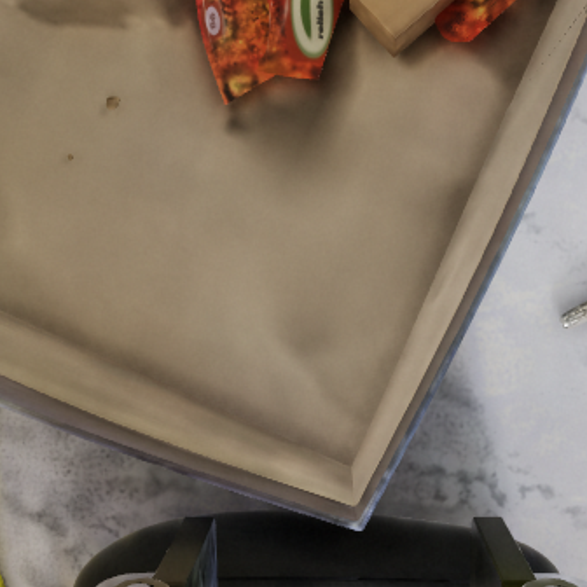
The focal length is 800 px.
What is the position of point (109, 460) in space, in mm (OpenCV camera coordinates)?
(-69, 62, 300)

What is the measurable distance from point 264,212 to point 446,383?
0.093 meters

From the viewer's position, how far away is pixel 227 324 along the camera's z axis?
0.983 feet

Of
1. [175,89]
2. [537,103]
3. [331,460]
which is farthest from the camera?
[175,89]

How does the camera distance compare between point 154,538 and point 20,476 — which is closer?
point 154,538

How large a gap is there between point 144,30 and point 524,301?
6.87 inches

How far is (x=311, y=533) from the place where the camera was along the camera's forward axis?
22.5cm

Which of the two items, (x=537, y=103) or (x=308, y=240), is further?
(x=308, y=240)

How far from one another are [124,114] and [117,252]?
52 mm

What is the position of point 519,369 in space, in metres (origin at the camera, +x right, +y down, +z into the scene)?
(0.085, 0.028, 0.295)

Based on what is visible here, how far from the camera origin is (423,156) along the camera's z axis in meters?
0.301

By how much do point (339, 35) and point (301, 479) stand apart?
172mm

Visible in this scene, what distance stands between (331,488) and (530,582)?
0.085 metres

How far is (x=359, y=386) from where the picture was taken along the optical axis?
0.295 metres

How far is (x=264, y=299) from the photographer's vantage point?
11.79 inches

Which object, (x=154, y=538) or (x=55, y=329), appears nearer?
(x=154, y=538)

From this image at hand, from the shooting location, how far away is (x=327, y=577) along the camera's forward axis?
0.215m

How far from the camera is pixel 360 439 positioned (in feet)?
0.961

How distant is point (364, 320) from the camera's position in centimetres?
29.7

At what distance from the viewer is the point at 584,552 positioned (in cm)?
28.8

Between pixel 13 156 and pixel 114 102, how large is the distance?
0.140 feet

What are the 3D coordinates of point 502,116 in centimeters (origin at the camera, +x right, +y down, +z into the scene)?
(7.8, -6.6, 30.1)

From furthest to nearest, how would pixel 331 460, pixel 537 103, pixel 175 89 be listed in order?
pixel 175 89
pixel 331 460
pixel 537 103
